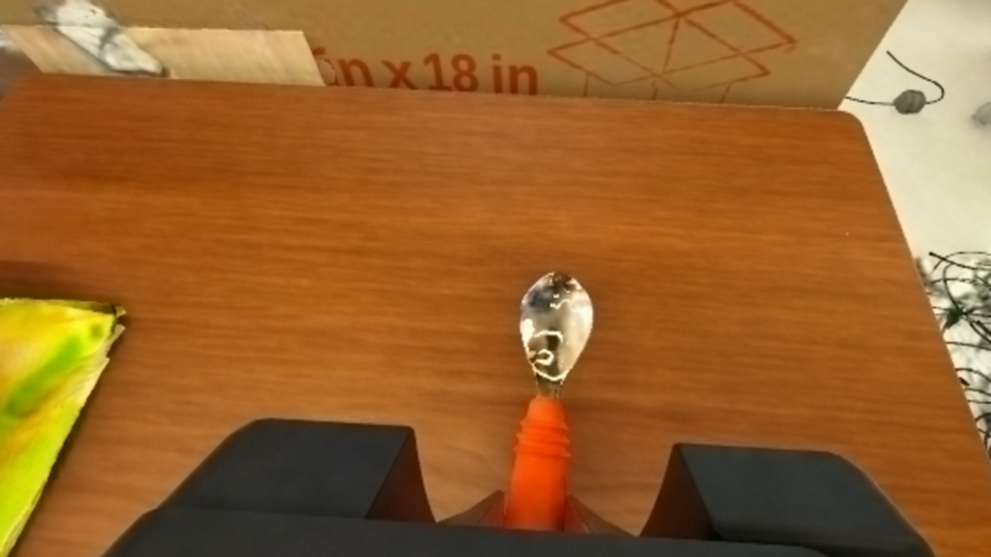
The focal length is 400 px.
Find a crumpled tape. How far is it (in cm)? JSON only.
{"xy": [119, 57], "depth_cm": 29.0}
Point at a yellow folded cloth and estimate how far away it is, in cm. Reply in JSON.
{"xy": [18, 335], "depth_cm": 19.1}
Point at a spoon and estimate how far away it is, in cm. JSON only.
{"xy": [556, 344], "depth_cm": 15.4}
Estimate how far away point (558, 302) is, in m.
0.161
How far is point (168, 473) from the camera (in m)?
0.181
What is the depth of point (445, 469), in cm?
18.1
